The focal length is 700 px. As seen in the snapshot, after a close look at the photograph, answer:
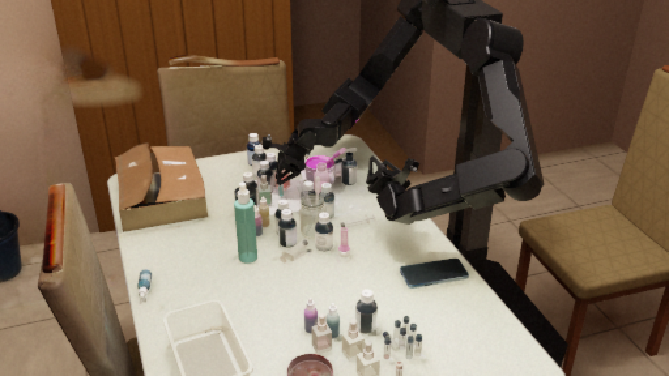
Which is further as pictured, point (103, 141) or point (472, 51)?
point (103, 141)

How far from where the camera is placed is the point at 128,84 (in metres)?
3.075

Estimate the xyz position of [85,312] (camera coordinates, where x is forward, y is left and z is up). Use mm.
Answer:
(1524, 543, -272)

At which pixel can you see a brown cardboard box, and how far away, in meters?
(135, 165), 2.045 meters

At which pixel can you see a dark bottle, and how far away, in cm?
(324, 243), 183.3 cm

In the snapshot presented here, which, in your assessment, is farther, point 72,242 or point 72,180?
point 72,180

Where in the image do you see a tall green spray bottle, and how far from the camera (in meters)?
[248,231], 1.752 meters

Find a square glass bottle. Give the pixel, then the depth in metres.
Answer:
(370, 360), 1.440 metres

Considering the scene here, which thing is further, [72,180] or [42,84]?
[72,180]

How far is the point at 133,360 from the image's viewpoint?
205.4cm

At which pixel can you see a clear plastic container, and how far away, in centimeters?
[183,329], 155.3 centimeters

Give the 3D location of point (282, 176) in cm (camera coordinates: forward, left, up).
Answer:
(206.2, 15.2, 3.3)

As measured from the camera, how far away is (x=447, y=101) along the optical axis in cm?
369.8

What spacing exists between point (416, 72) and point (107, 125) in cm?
162.5

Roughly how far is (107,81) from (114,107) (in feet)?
0.413

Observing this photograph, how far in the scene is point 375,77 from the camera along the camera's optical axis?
2172 millimetres

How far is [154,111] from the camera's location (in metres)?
3.174

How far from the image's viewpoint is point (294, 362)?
4.900 ft

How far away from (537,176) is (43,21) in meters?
2.193

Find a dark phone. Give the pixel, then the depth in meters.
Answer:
(442,274), 1.750 meters

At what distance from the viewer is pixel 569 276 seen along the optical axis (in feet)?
7.920

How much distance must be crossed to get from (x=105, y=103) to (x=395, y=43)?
5.114ft

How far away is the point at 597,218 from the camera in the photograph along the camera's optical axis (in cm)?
270.1
